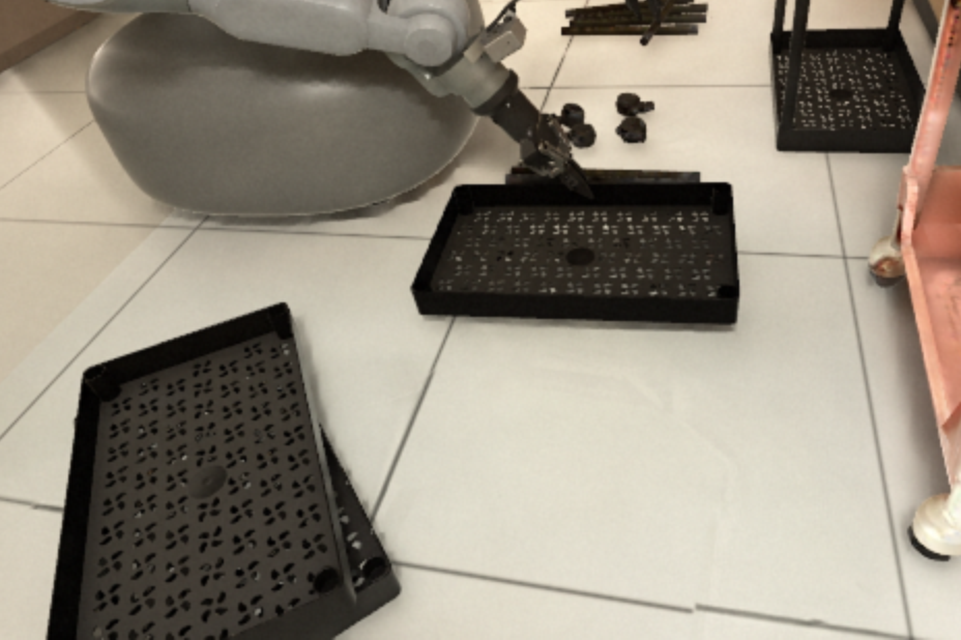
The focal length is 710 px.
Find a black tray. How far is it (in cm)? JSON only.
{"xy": [539, 305], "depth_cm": 77.9}
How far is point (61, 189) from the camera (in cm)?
121.1
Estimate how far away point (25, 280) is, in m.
1.01
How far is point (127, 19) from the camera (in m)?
1.91
